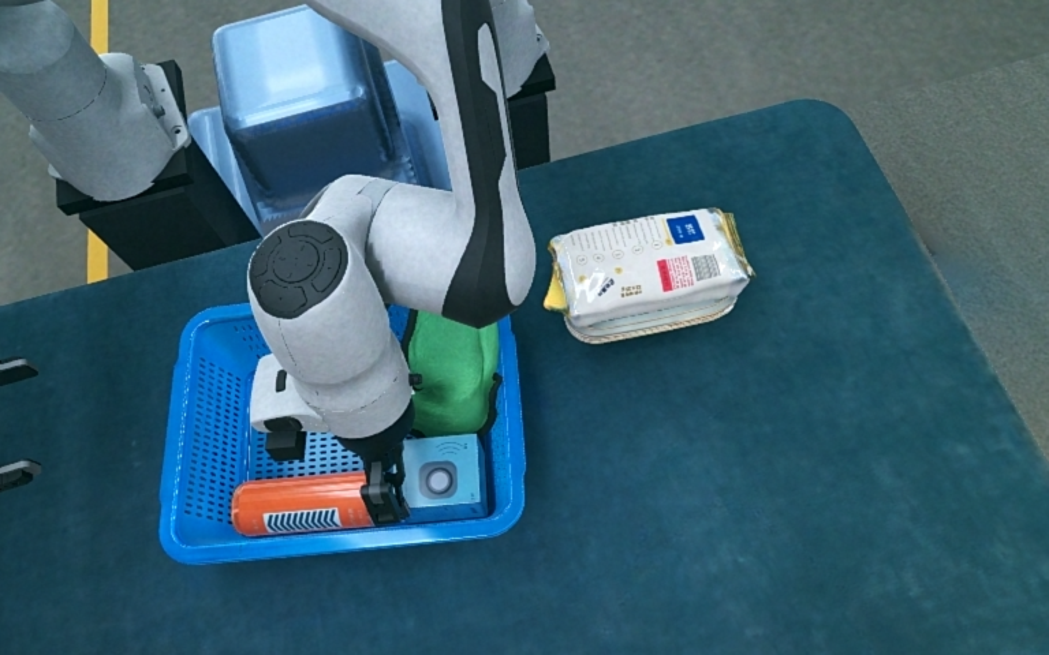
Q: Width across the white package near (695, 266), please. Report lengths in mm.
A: 102
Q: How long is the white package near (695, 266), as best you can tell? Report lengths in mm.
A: 211
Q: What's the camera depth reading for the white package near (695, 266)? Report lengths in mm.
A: 830
